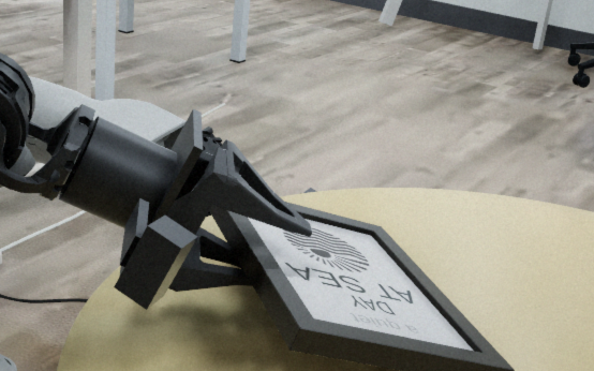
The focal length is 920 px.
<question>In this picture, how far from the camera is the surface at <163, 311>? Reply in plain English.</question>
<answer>From where the picture was taken, the surface at <163, 311> is about 24.3 inches away.</answer>
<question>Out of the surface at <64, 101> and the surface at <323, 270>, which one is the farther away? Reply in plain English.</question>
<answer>Between the surface at <323, 270> and the surface at <64, 101>, the one that lies farther from the camera is the surface at <64, 101>.</answer>
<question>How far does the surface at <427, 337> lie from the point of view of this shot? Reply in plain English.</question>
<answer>Seen from the camera, the surface at <427, 337> lies at a depth of 22.7 inches.</answer>
